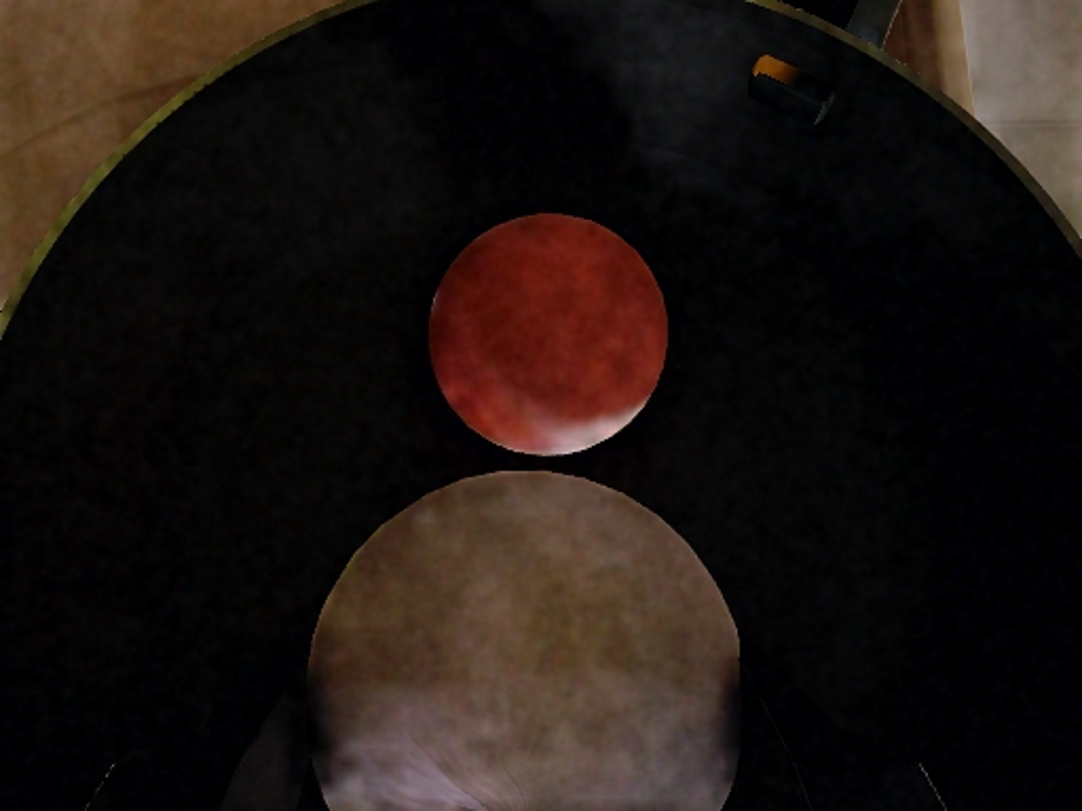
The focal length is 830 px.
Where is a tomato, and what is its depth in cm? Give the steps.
Location: (533, 319)
Edges: (548, 213), (548, 455)
Apparent span = 455 - 213 = 242 px
True span ~ 4.7 cm
Depth = focal length * true span / apparent span = 830 * 4.7 / 242 = 16.1 cm
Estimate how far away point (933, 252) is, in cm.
17.5
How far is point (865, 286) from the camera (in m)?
0.185
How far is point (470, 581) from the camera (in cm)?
8.8
